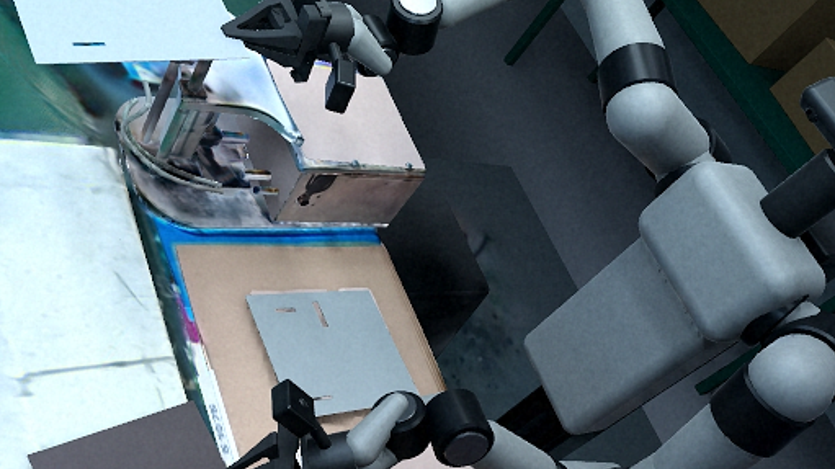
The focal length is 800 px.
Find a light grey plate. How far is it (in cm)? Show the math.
Location: (93, 2)
Opposite edges: (13, 0), (222, 0)
Apparent size = 222 − 13 = 209 px
True size ≈ 20.7 cm
Depth = focal length × true size ÷ apparent size = 800 × 20.7 ÷ 209 = 79.2 cm
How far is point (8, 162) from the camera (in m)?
1.011
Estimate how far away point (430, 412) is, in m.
0.826
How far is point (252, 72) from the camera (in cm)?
109.3
